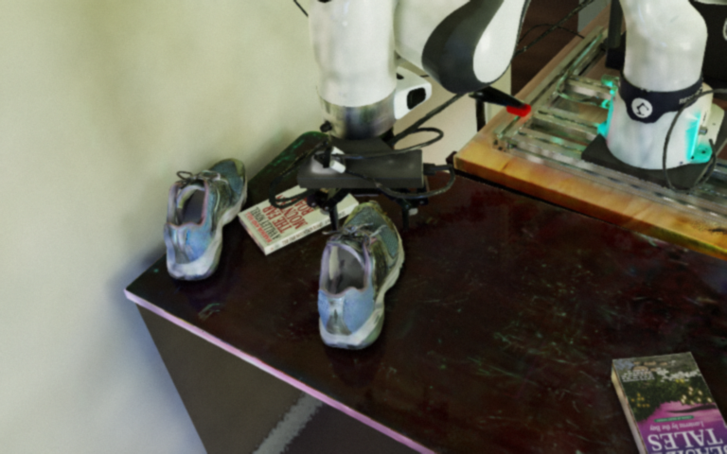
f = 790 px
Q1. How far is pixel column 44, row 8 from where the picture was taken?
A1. The z-distance from the camera to pixel column 44, row 8 is 41.3 inches.

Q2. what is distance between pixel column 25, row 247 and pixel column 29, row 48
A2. Between pixel column 25, row 247 and pixel column 29, row 48, the distance is 11.2 inches.

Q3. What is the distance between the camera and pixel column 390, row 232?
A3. Pixel column 390, row 232 has a depth from the camera of 47.5 inches.

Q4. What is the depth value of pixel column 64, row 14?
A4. Seen from the camera, pixel column 64, row 14 lies at a depth of 42.4 inches.

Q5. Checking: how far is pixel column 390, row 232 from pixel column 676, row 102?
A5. The straight-line distance between pixel column 390, row 232 and pixel column 676, row 102 is 18.5 inches.

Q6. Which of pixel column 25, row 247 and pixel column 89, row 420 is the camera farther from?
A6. Of pixel column 25, row 247 and pixel column 89, row 420, the one farther from the camera is pixel column 89, row 420.

